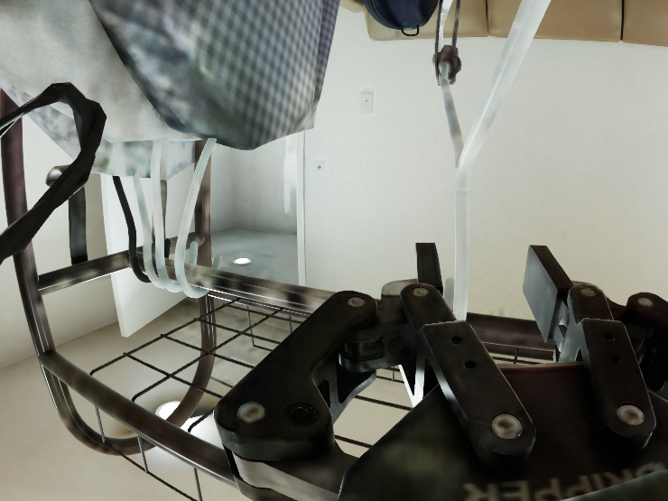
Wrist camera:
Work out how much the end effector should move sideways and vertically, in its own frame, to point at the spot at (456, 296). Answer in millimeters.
Left 3 millimeters / down 36 millimeters.
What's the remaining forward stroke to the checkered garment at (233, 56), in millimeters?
About 178 millimeters.
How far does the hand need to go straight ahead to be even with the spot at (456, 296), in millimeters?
About 38 millimeters.
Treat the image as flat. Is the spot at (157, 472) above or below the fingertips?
Below.
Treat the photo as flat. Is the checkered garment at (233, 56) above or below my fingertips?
Above.
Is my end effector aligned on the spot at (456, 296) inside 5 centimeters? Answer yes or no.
Yes.
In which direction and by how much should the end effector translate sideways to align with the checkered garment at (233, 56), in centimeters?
Left 16.6 centimeters.
